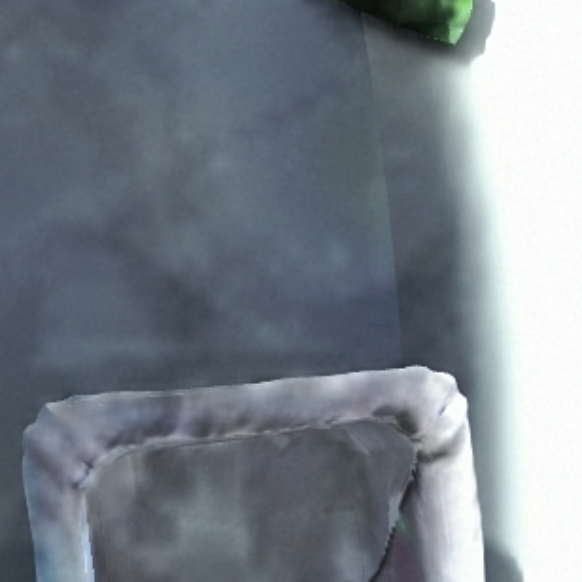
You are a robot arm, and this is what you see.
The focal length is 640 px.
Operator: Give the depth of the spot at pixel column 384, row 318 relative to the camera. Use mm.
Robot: 303
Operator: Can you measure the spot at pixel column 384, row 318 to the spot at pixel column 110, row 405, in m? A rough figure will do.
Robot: 0.16
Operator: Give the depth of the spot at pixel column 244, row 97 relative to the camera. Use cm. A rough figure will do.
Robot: 30
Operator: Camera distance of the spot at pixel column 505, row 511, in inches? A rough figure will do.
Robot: 12
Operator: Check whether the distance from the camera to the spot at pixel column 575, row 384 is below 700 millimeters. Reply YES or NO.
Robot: YES
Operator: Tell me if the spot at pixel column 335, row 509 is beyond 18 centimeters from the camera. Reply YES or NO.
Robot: YES
